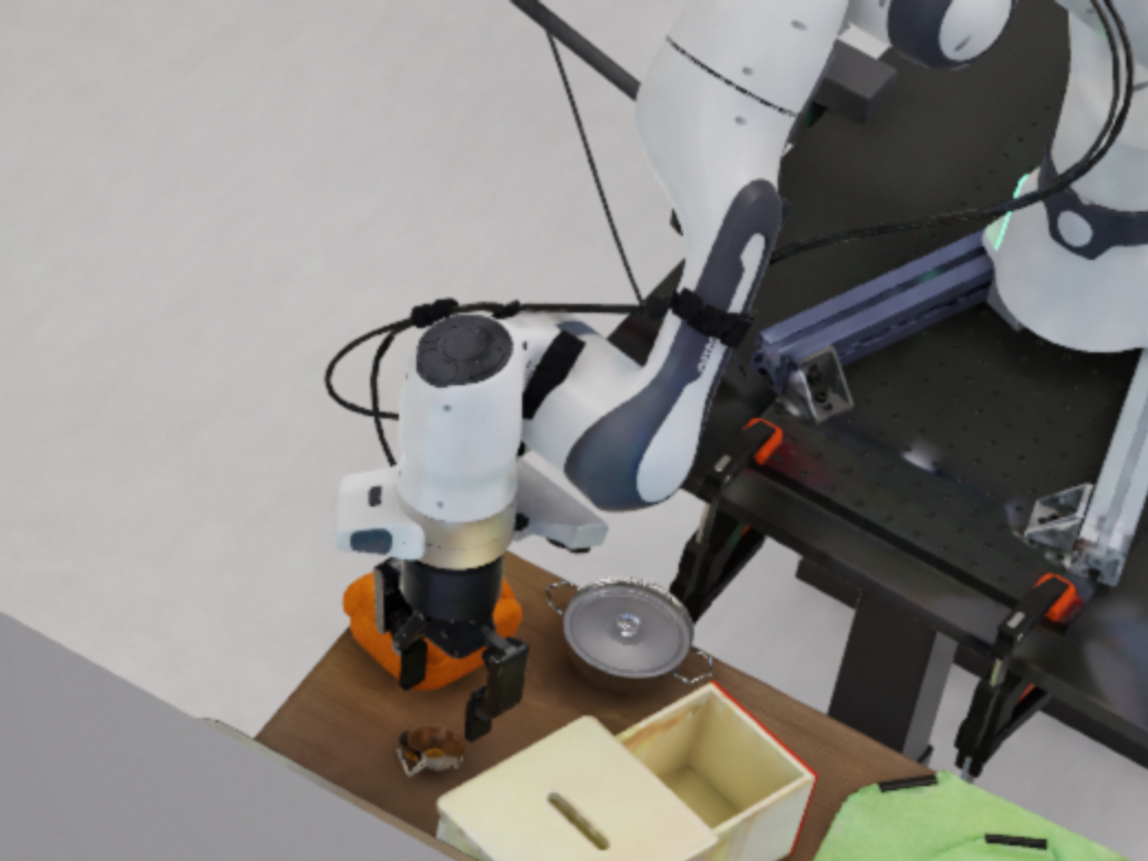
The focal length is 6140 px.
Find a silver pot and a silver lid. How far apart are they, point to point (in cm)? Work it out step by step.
Silver pot: at (642, 584), depth ≈ 474.5 cm
Silver lid: at (604, 619), depth ≈ 470.5 cm
Gap across the image ≈ 3.8 cm
Depth gap = 474.5 − 470.5 = 4.0 cm
Total distance = √(gap across the image² + depth gap²) = √(3.8² + 4.0²) = 5.5 cm
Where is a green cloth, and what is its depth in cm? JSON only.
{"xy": [915, 846], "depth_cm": 465.1}
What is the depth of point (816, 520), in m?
4.781
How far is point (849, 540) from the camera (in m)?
4.772
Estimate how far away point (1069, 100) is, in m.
4.779
